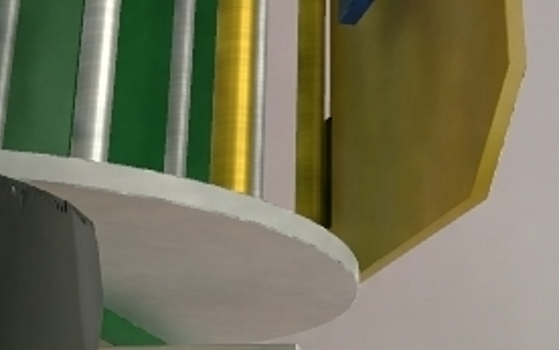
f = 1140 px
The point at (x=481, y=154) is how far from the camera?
6.4 inches
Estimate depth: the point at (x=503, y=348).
21.1 inches
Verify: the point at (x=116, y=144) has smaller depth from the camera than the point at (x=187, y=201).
no
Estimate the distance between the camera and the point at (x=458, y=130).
6.7 inches
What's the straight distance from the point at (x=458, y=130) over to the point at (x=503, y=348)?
15.1 inches
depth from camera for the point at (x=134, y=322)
8.9 inches
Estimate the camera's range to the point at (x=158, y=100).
11.7 inches
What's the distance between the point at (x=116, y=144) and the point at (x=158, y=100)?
0.6 inches
